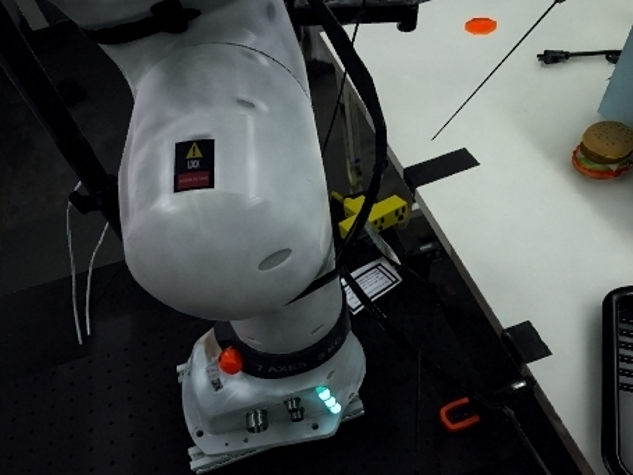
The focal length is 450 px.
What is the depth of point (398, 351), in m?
0.596
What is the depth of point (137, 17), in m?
0.233
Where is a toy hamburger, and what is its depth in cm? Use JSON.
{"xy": [596, 153], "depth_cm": 64.9}
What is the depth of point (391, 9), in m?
0.706
